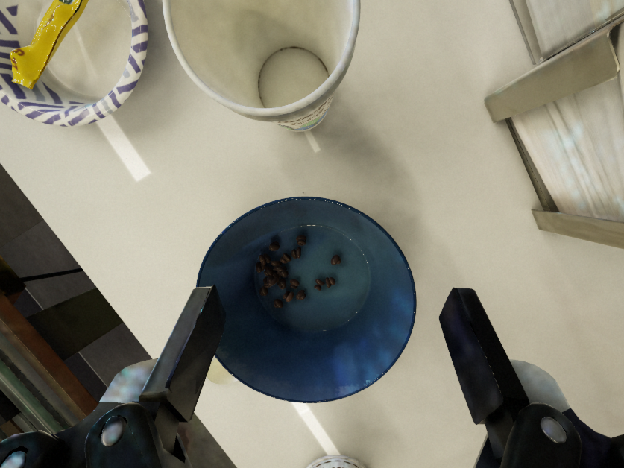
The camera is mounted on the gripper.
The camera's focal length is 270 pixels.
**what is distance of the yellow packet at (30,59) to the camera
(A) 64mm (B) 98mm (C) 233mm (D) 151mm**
C

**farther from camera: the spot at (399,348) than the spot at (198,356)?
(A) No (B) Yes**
B

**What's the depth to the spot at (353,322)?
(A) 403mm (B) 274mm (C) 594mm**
B

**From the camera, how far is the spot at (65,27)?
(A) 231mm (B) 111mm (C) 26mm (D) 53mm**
A

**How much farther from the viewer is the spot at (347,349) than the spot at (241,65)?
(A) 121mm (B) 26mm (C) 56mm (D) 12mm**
C

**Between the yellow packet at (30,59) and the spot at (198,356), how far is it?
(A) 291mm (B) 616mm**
A

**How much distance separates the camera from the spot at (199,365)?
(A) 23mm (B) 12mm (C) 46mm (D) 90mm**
D

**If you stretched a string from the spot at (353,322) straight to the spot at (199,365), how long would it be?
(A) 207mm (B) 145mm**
A

